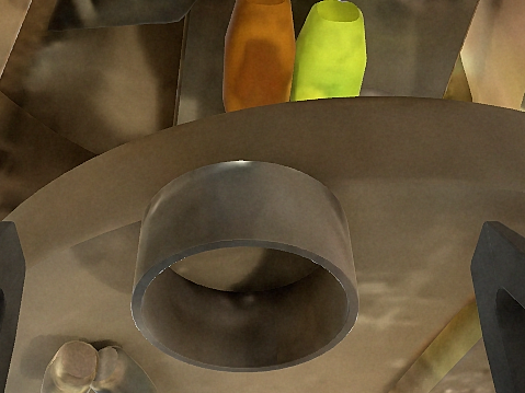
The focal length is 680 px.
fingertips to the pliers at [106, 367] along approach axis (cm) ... 3.7
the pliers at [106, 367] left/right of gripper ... left
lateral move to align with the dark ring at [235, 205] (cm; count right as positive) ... -0.3
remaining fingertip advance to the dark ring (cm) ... 2.1
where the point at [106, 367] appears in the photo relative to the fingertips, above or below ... below
